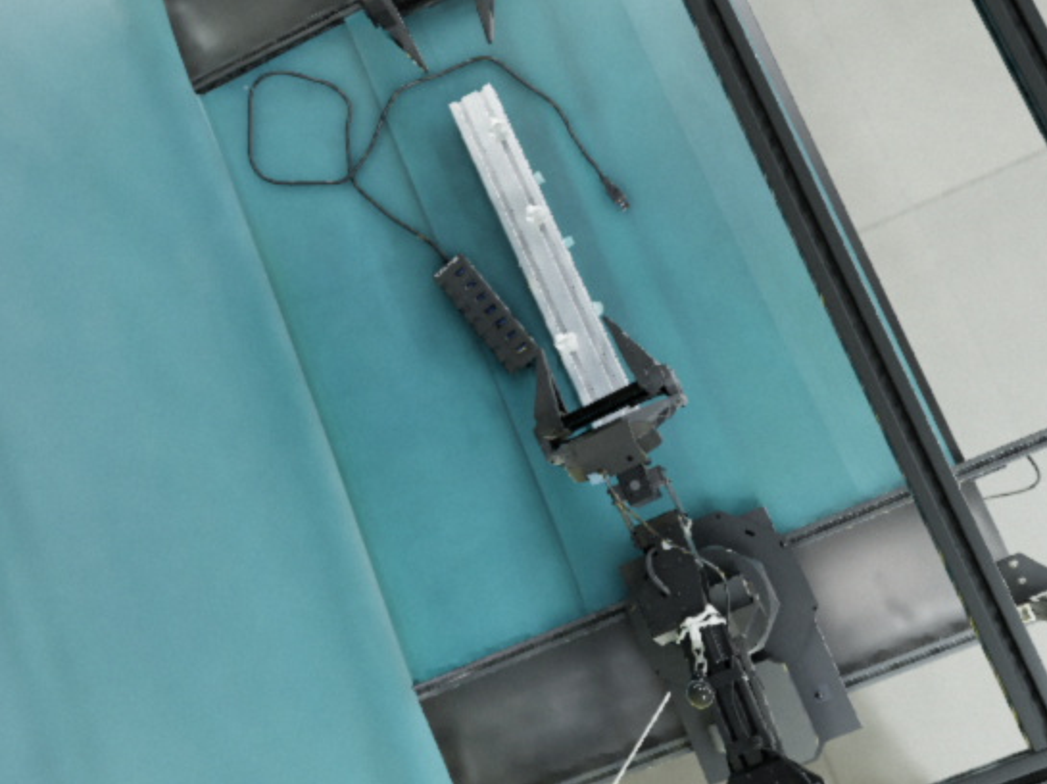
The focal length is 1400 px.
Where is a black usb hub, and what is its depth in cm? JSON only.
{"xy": [479, 314], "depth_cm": 175.2}
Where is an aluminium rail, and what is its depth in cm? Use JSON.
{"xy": [596, 375], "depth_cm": 169.5}
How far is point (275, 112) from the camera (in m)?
1.885
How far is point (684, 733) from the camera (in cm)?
164.5
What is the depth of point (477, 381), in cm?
176.2
